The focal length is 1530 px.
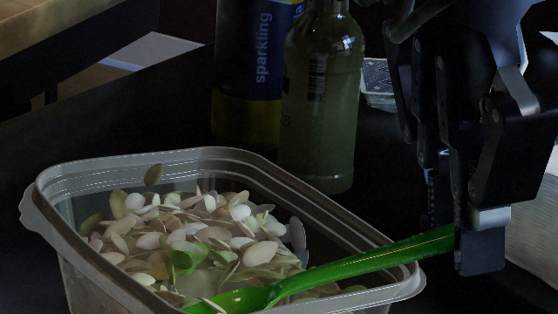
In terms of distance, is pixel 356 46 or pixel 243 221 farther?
pixel 356 46

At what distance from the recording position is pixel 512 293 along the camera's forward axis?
0.76 meters

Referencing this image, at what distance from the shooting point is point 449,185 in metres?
0.70

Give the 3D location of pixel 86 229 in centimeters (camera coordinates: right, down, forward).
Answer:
(-9.7, 3.7, 76.6)

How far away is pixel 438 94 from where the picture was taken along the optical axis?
65.5 cm

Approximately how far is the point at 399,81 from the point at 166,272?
0.14m

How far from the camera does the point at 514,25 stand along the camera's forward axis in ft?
2.05

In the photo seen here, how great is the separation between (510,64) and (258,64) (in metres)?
0.37

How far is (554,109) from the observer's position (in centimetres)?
60.9

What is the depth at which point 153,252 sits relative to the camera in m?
0.73

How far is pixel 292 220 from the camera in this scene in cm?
75.5

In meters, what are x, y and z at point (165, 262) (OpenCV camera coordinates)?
(-0.054, 0.050, 0.722)

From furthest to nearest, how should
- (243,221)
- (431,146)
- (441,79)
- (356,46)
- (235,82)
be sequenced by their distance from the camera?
(235,82) → (356,46) → (243,221) → (431,146) → (441,79)

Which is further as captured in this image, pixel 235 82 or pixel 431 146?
pixel 235 82

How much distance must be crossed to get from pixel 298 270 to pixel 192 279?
0.05 meters

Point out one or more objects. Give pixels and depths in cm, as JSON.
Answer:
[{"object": "green plastic spoon", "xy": [317, 276], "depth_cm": 68.0}]

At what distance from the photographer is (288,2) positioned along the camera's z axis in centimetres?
97.2

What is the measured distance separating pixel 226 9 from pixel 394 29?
0.49m
